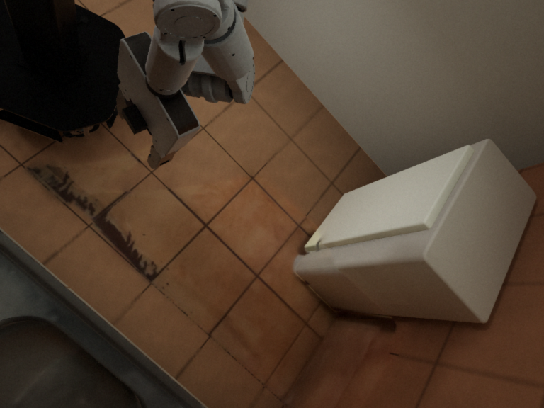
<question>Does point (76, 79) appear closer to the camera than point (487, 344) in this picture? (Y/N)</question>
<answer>N</answer>
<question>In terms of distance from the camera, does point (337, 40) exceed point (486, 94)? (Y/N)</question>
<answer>Y</answer>
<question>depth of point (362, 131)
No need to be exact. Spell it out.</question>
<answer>two hundred fourteen centimetres</answer>
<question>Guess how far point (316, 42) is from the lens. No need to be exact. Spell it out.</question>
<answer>one hundred eighty-nine centimetres</answer>
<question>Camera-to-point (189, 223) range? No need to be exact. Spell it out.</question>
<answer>one hundred sixty-eight centimetres</answer>
